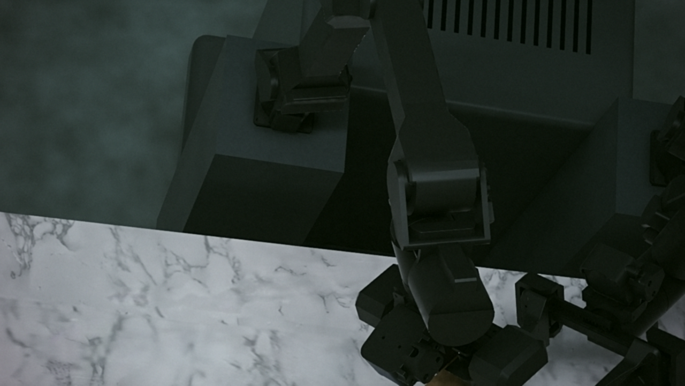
Input: Need the closer of the surface at (375,185) and the surface at (632,292) to the camera. Answer in a sentence.
Output: Comparing the surface at (375,185) with the surface at (632,292), the nearer to the camera is the surface at (632,292).
Input: Need the closer of the surface at (651,306) and the surface at (335,211) to the camera. Answer in a sentence.
Output: Comparing the surface at (651,306) with the surface at (335,211), the nearer to the camera is the surface at (651,306).
Input: i need the depth for the surface at (278,150)
Answer in a sentence.
Output: Seen from the camera, the surface at (278,150) lies at a depth of 2.26 m.
Input: Please tell me the depth of the surface at (558,274) as seen from the camera. Answer in a sentence.
Output: The scene depth at the surface at (558,274) is 2.52 m.
Input: Guess how far the surface at (286,151) is from the lens. Answer in a sentence.
Output: The z-distance from the camera to the surface at (286,151) is 2.26 m.
